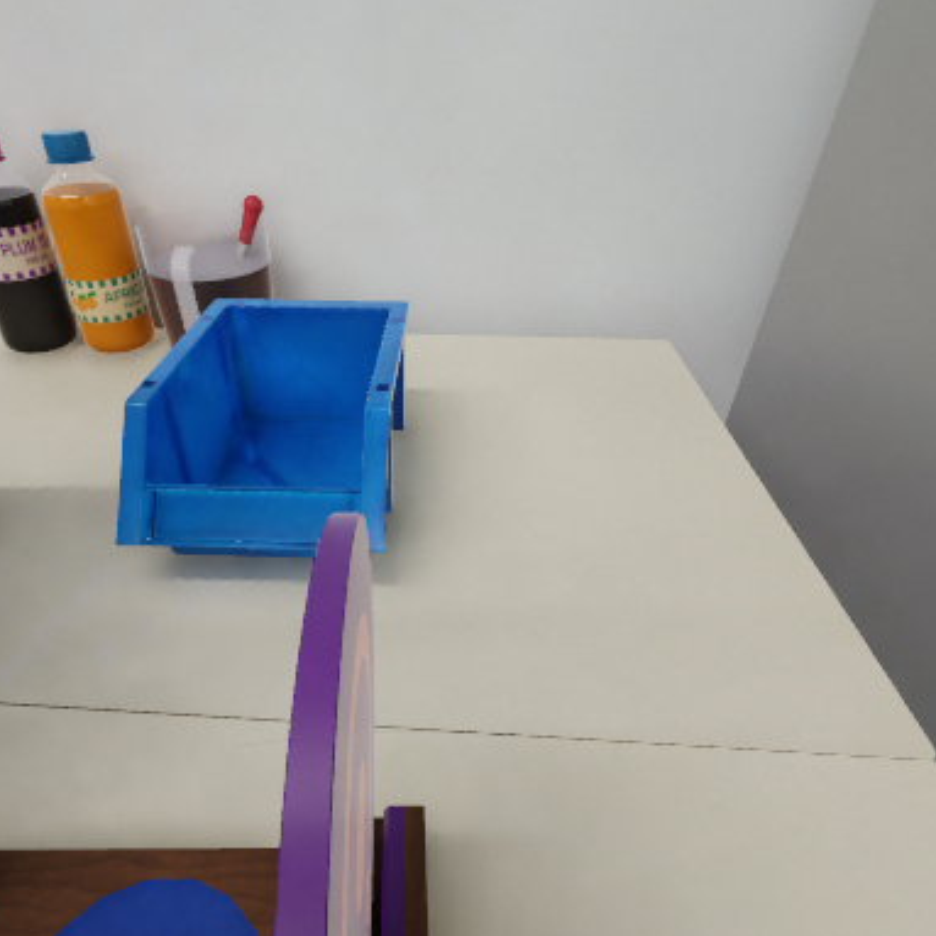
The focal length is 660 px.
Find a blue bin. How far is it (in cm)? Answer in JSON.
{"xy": [252, 392], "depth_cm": 43.1}
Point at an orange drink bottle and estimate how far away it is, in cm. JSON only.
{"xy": [103, 233], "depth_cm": 48.5}
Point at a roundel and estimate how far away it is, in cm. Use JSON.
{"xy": [311, 837], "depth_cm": 6.5}
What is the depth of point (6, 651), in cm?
28.2
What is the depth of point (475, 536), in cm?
34.2
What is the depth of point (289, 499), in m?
0.29
